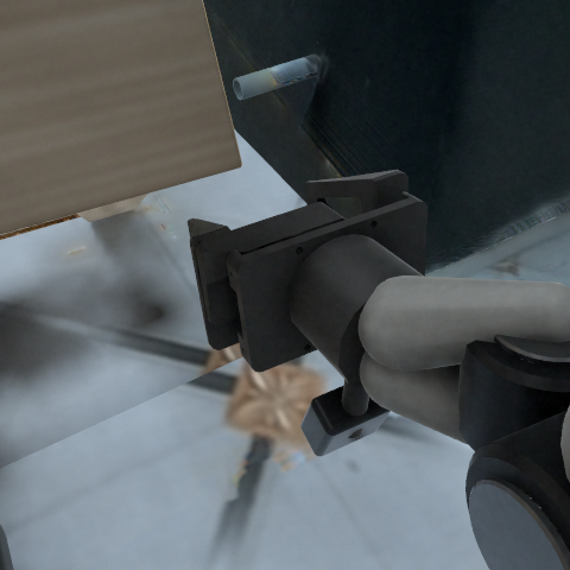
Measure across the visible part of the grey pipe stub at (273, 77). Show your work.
Real size ≈ 9.0 cm
Edge pixels: (234, 90), (320, 63)
Size in pixels = √((320 − 234)² + (90 − 63)²) = 90 px
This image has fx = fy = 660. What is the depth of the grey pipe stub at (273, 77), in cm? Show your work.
Depth = focal length × real size ÷ size in pixels = 660 × 9.0 ÷ 90 = 66.0 cm
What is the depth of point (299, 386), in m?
0.533
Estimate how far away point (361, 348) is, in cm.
28.1
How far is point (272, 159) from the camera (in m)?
0.783
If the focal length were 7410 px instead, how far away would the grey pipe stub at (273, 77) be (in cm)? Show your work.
Depth = focal length × real size ÷ size in pixels = 7410 × 9.0 ÷ 90 = 741.0 cm
